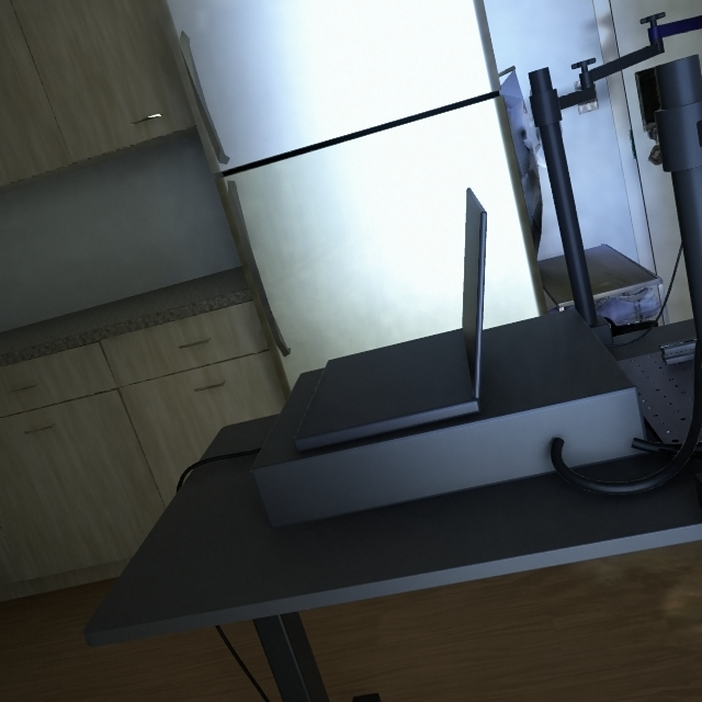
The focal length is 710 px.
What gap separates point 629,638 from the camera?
162.6cm

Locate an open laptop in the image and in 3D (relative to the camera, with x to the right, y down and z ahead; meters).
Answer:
(354, 388), at (0.006, 0.055, 1.030)

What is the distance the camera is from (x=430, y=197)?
5.847 ft

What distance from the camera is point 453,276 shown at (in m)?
1.838

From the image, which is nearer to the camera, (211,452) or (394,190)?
(211,452)

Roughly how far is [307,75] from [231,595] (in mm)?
1308

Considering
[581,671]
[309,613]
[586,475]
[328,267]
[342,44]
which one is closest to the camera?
[586,475]

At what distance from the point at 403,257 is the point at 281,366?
17.57 inches

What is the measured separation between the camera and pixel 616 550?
71.0cm

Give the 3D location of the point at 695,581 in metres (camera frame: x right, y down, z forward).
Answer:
(0.843, 0.564, 1.740)

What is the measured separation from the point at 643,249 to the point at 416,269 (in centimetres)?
118.6

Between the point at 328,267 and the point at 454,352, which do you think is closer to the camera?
the point at 454,352

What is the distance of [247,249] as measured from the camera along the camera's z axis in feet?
5.813

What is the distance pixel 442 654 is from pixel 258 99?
1.432 meters

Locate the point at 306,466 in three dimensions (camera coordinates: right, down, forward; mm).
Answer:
(-56, 145, 891)

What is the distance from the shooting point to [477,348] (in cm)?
84.3

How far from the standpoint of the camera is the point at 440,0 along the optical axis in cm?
164.6

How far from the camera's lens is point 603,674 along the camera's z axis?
1551mm
